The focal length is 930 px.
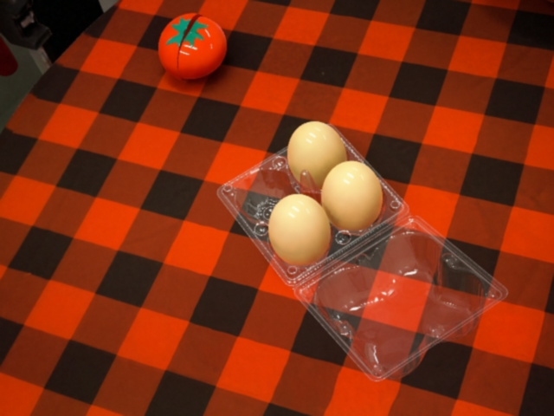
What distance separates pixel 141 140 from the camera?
2.579 ft

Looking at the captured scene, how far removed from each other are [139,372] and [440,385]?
0.21 meters

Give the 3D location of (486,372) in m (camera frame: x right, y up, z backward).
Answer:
(0.142, -0.111, -0.628)

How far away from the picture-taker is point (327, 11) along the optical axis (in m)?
0.84

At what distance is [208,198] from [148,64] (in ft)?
0.54

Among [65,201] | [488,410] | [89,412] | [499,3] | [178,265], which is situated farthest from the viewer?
[499,3]

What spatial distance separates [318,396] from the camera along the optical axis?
2.087 ft

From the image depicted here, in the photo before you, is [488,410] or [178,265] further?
[178,265]

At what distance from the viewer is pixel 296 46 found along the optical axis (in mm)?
821

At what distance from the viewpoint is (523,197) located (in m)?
0.70

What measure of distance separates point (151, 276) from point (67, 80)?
230 millimetres

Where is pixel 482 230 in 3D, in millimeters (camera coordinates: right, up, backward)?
(152, -17, -689)

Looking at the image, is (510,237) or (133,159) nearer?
(510,237)

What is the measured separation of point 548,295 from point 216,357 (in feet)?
0.78

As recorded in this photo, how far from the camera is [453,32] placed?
2.633ft

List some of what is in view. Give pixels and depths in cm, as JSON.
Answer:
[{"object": "egg", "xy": [289, 239], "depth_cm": 64.9}, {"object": "red tomato", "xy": [173, 43], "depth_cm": 78.5}]

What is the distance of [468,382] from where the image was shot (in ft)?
2.05

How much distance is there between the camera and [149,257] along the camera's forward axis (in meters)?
0.72
